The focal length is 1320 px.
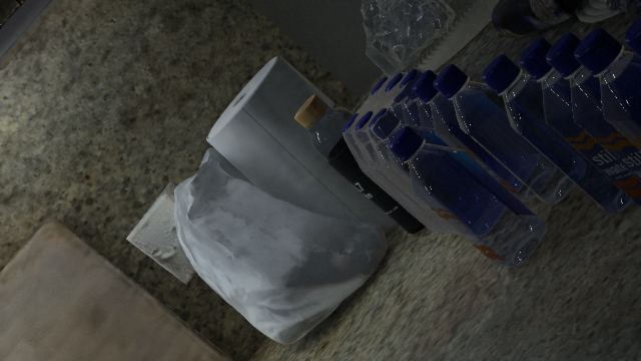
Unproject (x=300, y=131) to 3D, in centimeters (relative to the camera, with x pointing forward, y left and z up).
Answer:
(183.0, 2.7, 6.7)

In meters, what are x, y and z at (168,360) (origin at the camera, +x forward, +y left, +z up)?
(1.925, 0.221, -0.262)

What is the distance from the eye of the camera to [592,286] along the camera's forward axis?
116.7 centimetres

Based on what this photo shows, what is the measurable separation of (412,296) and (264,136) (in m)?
0.37

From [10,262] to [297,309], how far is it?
0.46 metres

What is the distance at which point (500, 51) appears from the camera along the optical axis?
151.4 cm

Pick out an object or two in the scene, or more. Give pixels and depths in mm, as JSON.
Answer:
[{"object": "water bottle", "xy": [487, 205], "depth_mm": 1330}, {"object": "white plastic bag", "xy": [319, 259], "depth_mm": 1764}]

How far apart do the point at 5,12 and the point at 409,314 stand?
0.62 meters

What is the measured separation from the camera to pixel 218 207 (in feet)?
5.94

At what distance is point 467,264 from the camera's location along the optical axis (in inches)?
58.78

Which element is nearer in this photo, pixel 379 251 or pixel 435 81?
pixel 435 81

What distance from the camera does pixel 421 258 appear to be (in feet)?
5.44

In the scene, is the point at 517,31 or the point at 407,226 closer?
the point at 517,31

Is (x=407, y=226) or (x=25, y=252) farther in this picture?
(x=25, y=252)

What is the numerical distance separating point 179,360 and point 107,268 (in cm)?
17.1

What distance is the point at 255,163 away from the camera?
185.2cm

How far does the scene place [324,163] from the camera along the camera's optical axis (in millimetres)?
1837

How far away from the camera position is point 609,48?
1.00 m
